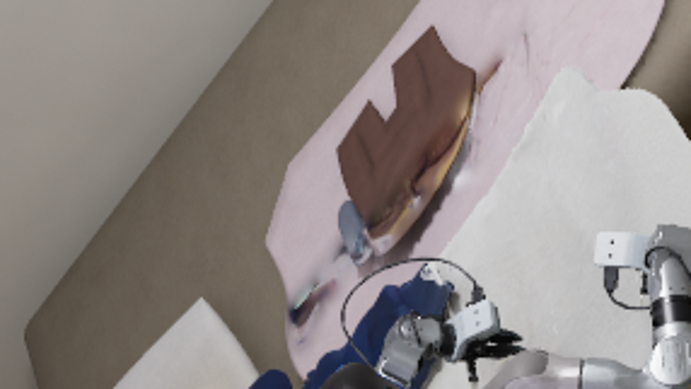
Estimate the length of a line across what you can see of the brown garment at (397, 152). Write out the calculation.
Real span: about 32.5 cm
Opposite edges: (358, 212), (458, 62)
Span in the image = sqrt((458 - 358)^2 + (212 - 62)^2) = 180 px
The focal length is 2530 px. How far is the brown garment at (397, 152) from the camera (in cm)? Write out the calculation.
Distance from the camera = focal length * real span / span in the image = 2530 * 32.5 / 180 = 456.8 cm
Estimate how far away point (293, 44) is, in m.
4.991
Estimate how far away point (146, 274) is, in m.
5.095
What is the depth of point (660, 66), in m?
4.150
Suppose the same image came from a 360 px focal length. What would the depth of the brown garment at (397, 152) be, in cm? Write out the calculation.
Distance from the camera = focal length * real span / span in the image = 360 * 32.5 / 180 = 65.0 cm
